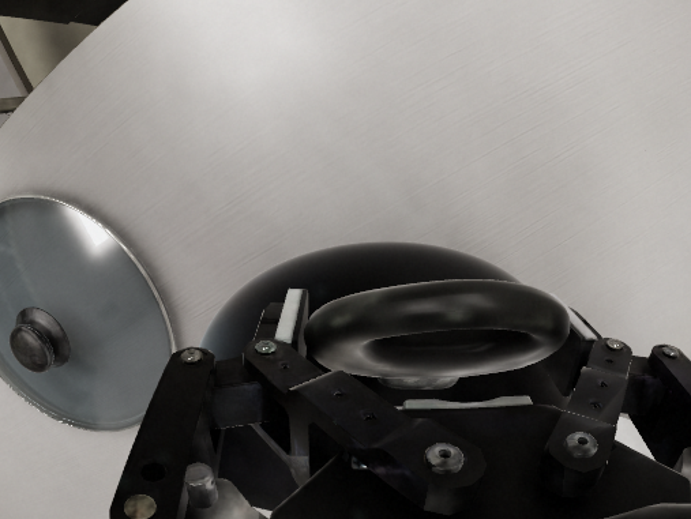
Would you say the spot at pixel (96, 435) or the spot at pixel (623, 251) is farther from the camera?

the spot at pixel (96, 435)

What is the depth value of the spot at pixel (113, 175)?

31.2 cm

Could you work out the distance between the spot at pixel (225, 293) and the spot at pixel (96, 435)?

24.7 cm

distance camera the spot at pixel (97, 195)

31.7 cm

